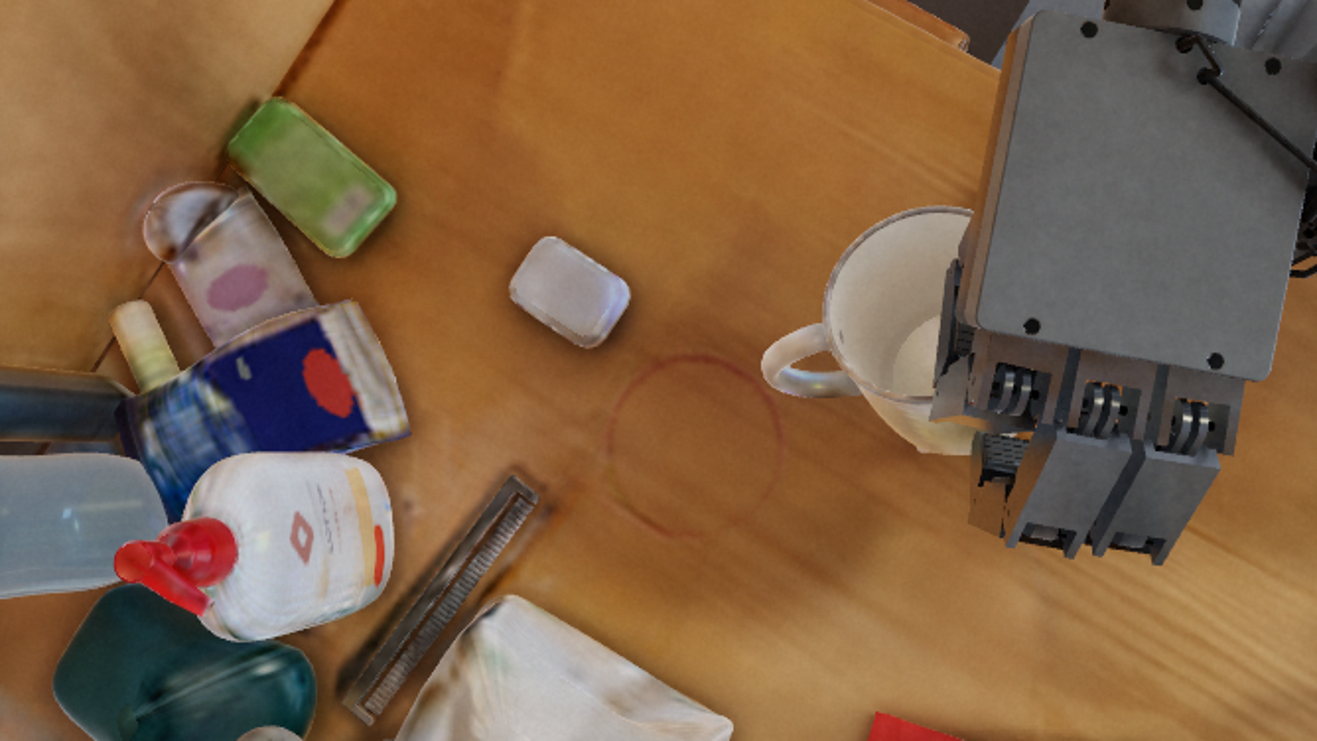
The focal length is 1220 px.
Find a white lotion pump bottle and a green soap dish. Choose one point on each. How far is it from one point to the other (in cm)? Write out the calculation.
White lotion pump bottle: pixel (277, 519), depth ≈ 51.0 cm
Green soap dish: pixel (290, 136), depth ≈ 65.4 cm
Difference across the image ≈ 18.3 cm
Depth difference = 65.4 − 51.0 = 14.4 cm
Straight-line distance = √(difference across the image² + depth difference²) = √(18.3² + 14.4²) = 23.3 cm
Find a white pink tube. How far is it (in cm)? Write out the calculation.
Pixel: (215, 223)
Edges: (181, 288), (273, 226)
Span in pixels = √((273 − 181)² + (288 − 226)²) = 111 px
True span ≈ 5.6 cm
Depth = focal length × true span ÷ span in pixels = 1220 × 5.6 ÷ 111 = 61.5 cm
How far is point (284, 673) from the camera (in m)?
0.601
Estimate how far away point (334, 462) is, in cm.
59.1
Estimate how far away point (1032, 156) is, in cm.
37.9
